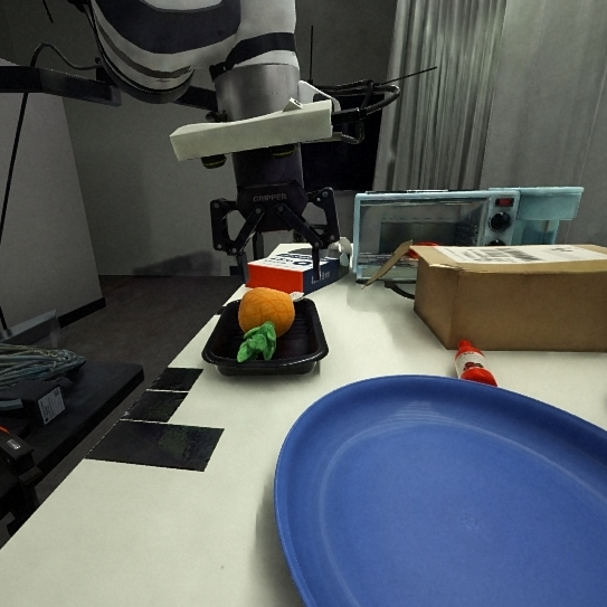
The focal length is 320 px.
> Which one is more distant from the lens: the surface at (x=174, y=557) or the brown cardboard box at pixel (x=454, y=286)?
Measured from the camera, the farther of the surface at (x=174, y=557) and the brown cardboard box at pixel (x=454, y=286) is the brown cardboard box at pixel (x=454, y=286).
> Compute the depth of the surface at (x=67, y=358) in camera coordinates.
Along the camera's viewing axis, the surface at (x=67, y=358) is 45.3 cm out.
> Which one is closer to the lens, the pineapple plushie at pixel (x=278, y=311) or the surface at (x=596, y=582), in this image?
Looking at the pineapple plushie at pixel (x=278, y=311) and the surface at (x=596, y=582), the camera sits closer to the surface at (x=596, y=582).
